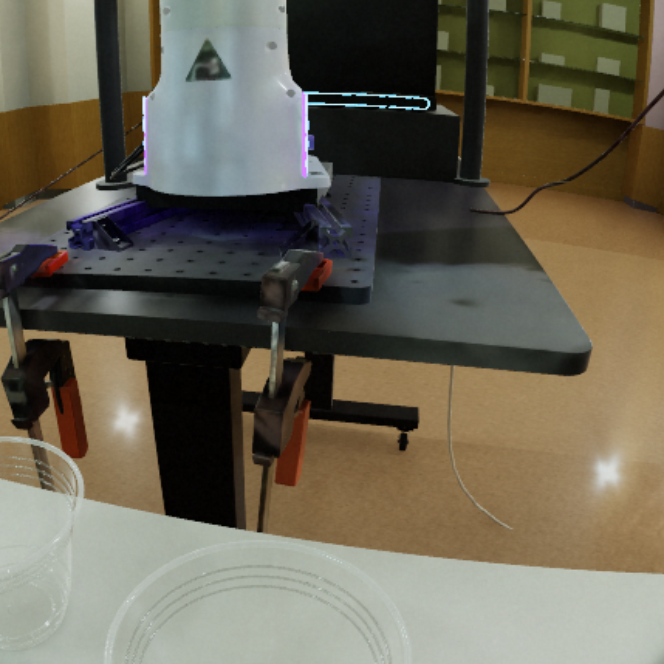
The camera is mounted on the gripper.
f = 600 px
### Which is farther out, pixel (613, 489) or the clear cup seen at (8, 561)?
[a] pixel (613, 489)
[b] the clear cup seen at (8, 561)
a

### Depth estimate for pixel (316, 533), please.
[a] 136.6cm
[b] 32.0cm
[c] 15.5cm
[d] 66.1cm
a

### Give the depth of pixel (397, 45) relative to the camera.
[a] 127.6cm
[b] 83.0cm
b

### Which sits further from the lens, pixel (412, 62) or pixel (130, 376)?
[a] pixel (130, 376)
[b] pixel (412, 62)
a

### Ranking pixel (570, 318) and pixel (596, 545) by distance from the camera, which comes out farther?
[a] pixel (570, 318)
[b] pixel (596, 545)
b

